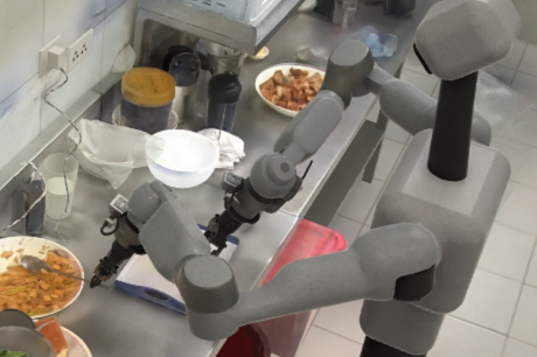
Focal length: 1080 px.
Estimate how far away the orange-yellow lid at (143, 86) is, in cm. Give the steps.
Real span ≈ 14.1 cm
Opposite edges: (121, 86), (176, 86)
Apparent span = 176 − 121 = 55 px
Depth = focal length × real span ÷ apparent span = 1080 × 14.1 ÷ 55 = 276.9 cm
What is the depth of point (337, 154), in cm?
289.2
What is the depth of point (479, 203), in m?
1.919
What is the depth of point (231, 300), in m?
1.773
